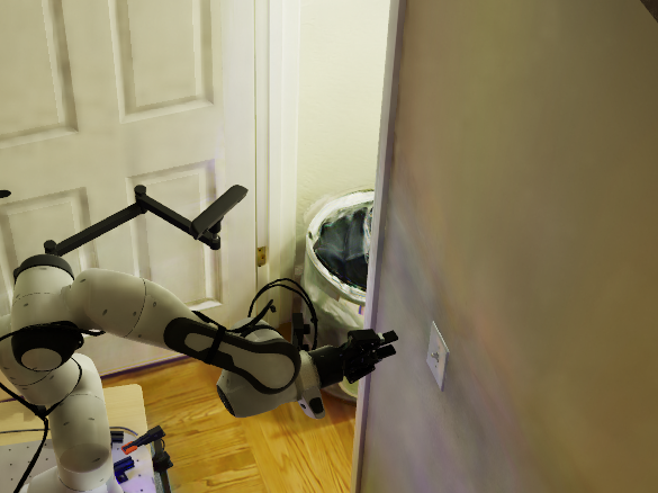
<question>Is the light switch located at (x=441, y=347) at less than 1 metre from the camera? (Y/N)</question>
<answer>N</answer>
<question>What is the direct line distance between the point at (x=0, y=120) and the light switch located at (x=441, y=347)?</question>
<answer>About 1.34 metres</answer>
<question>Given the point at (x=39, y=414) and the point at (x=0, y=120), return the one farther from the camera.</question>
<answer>The point at (x=0, y=120)</answer>
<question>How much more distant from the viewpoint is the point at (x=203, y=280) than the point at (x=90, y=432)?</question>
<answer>About 1.47 metres</answer>
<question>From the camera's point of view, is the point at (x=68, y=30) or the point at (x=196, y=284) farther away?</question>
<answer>The point at (x=196, y=284)</answer>
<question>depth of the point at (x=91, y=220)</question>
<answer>About 3.81 metres</answer>
